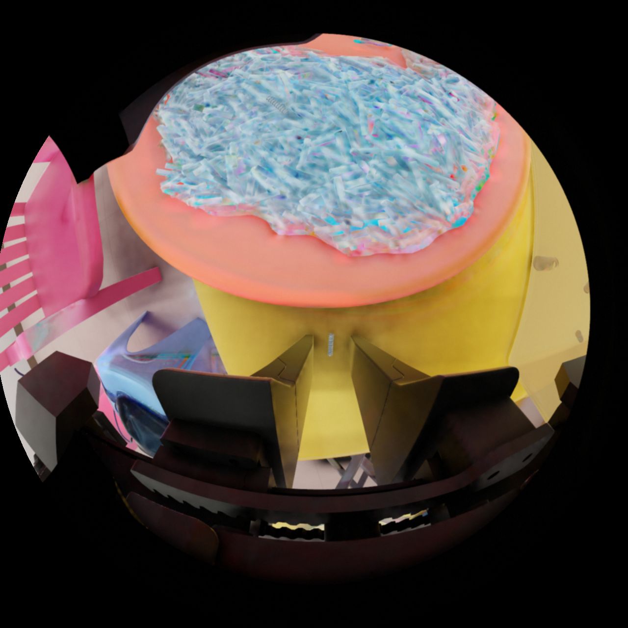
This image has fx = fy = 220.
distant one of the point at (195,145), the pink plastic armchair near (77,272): pink plastic armchair near (77,272)
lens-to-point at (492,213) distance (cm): 6.3
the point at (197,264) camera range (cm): 7.1
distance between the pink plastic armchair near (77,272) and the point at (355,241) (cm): 55.1
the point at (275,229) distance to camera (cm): 7.8
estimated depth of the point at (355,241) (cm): 7.3
